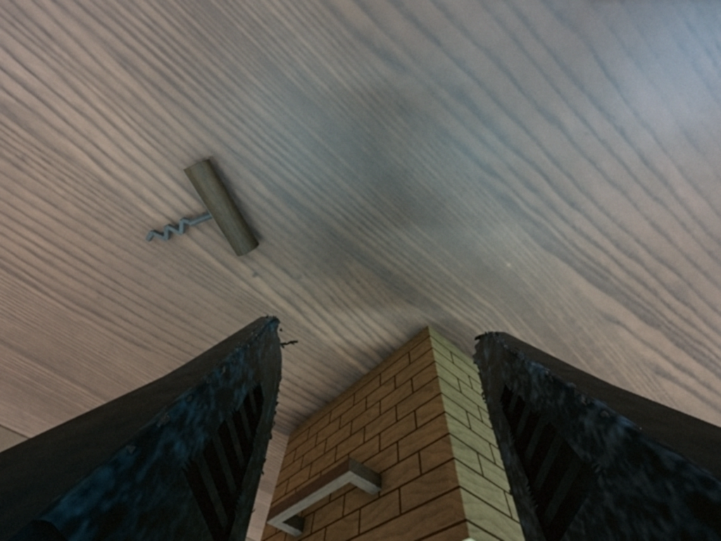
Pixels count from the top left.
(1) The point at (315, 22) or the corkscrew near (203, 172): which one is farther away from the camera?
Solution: the corkscrew near (203, 172)
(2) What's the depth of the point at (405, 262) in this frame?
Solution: 8.8 inches
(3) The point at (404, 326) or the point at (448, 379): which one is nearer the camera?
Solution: the point at (448, 379)
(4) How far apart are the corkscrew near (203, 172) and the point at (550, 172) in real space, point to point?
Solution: 8.1 inches
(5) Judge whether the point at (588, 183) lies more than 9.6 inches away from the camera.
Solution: no
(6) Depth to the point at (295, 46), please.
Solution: 6.6 inches
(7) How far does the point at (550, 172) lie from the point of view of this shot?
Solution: 7.4 inches
